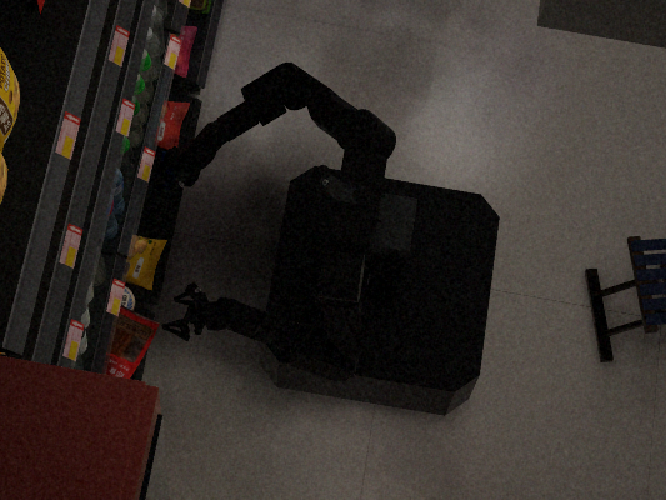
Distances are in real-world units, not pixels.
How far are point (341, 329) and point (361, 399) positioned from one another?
45.3cm

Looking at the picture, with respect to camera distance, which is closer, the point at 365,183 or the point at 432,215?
the point at 365,183

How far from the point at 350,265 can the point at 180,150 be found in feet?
2.618

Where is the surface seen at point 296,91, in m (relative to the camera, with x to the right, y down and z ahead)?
(-0.099, -0.431, 4.546)

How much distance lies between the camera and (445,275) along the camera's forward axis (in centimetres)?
465.3

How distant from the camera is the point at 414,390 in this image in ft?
14.948

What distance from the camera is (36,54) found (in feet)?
11.156

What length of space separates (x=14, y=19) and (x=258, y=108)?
1.219 m

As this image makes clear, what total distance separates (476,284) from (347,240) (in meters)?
0.627

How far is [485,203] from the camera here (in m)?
4.752

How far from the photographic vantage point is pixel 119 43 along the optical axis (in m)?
3.835

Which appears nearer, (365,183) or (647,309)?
(365,183)

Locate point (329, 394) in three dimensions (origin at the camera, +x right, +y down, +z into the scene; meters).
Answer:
(-0.011, 0.407, 4.692)

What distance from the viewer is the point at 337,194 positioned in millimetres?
4190

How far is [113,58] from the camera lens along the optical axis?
12.512 ft

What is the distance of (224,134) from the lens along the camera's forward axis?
4600 mm

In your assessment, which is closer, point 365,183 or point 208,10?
point 365,183
